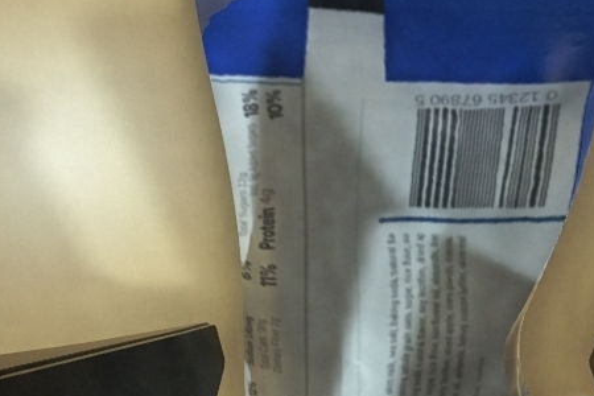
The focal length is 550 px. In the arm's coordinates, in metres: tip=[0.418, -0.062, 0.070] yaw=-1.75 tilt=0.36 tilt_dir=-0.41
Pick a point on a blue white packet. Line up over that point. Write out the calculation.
Blue white packet: at (411, 165)
Going straight down, the gripper lands at: (397, 309)
Offset right in the picture ≈ 0.000 m
Offset up in the picture ≈ 0.035 m
Picture right, in the arm's axes = (cos(yaw), sin(yaw)) = (cos(-1.75), sin(-1.75)) = (-0.178, -0.984)
Picture up, in the arm's axes = (-sin(yaw), cos(yaw)) = (0.984, -0.178)
Move = offset right × picture right + offset up × picture up = 0.000 × (-0.178, -0.984) + 0.035 × (0.984, -0.178) = (0.034, -0.006) m
Goal = tip + move = (0.418, -0.062) + (0.034, -0.006) = (0.452, -0.068) m
Length of the move = √(0.034² + (-0.006)²) = 0.035 m
Lined up before the move (within 0.02 m)? 0.035 ≥ 0.02, so no
